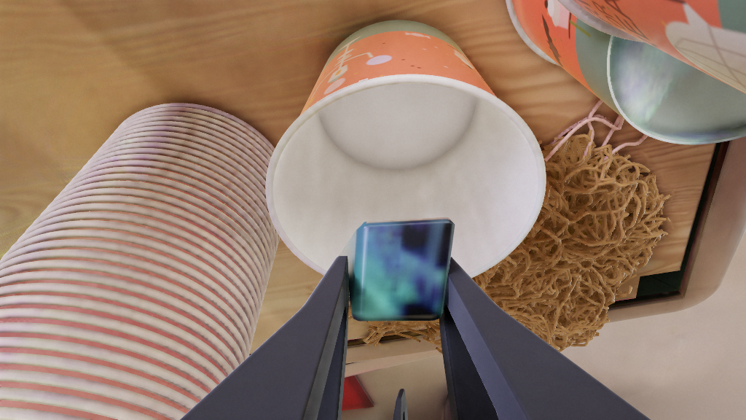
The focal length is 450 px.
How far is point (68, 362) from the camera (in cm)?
19.7
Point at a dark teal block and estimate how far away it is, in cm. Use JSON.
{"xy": [401, 258], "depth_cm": 11.8}
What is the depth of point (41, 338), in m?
0.20
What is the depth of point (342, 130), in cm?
37.8
